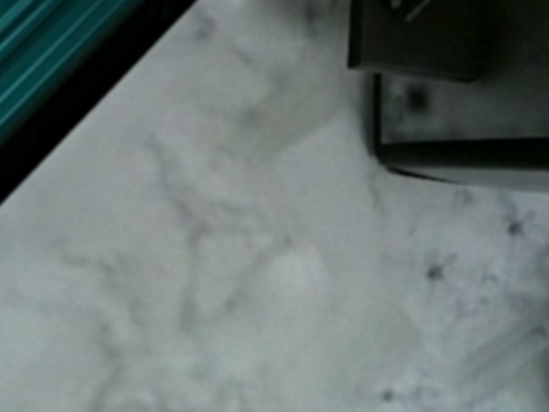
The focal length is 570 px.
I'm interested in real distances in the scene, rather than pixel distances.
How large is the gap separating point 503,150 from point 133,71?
0.151 m

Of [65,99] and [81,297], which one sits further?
[65,99]

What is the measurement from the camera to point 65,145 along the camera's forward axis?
236 mm

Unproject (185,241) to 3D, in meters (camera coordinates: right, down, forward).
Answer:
(-0.040, 0.016, 0.256)

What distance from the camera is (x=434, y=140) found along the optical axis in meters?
0.227

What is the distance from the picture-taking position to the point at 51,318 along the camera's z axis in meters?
0.241

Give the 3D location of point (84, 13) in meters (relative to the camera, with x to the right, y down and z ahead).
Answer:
(-0.082, -0.083, 0.242)

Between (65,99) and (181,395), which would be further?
(65,99)

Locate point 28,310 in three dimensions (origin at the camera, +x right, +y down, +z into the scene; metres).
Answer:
(-0.101, 0.043, 0.237)

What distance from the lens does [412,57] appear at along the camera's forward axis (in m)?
0.189

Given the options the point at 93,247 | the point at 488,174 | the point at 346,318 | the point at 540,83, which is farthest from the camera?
the point at 346,318

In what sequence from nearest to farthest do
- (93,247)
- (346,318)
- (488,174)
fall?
(488,174) → (93,247) → (346,318)

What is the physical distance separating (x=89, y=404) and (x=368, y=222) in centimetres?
15.2

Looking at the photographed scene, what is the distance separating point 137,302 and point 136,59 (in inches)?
5.03

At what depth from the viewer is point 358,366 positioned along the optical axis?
0.955ft

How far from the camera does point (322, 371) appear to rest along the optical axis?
285 millimetres

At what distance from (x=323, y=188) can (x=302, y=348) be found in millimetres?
78

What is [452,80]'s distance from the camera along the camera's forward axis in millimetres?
200

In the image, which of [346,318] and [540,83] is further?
[346,318]

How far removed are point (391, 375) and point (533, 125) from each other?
0.540 feet

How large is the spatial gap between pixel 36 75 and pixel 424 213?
0.196 metres

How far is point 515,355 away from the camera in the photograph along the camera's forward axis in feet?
1.062

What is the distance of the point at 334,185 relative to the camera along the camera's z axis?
27.8 centimetres
